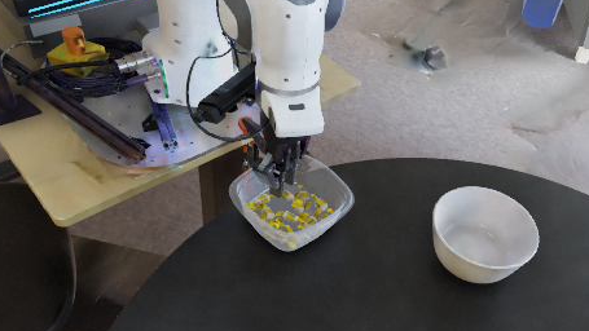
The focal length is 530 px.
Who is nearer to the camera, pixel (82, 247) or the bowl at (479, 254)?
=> Comparing pixel (82, 247) and the bowl at (479, 254), the smaller distance from the camera belongs to the bowl at (479, 254).
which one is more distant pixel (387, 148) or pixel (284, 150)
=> Comparing pixel (284, 150) and pixel (387, 148), the more distant object is pixel (387, 148).
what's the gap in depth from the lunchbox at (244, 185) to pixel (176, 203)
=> Pixel (176, 203) is farther from the camera than the lunchbox at (244, 185) by 1.008 m.
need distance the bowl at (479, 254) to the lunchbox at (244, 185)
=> distance from the bowl at (479, 254) to the lunchbox at (244, 185) is roughly 0.394 m
